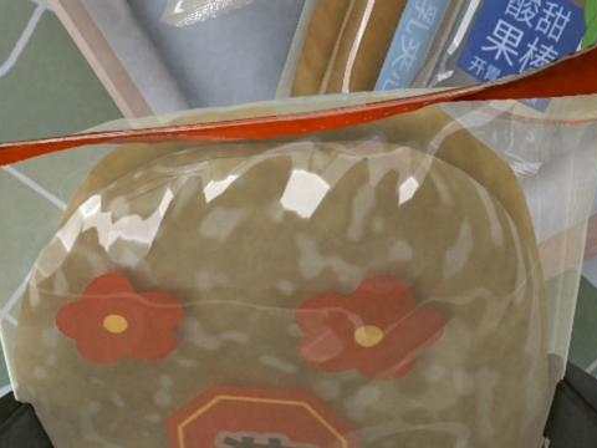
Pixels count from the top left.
How far is the spot at (x=255, y=44) from where the picture was taken?
=> It's roughly 207 millimeters from the lens.
please estimate depth for the spot at (x=585, y=340)
=> The camera is 247 millimeters from the spot at (x=585, y=340).
How long would a straight line from the spot at (x=255, y=44) to the spot at (x=556, y=397) be?
=> About 153 millimeters.
I want to know how far the spot at (x=556, y=397) is from the camera.
=> 87 millimeters, roughly.
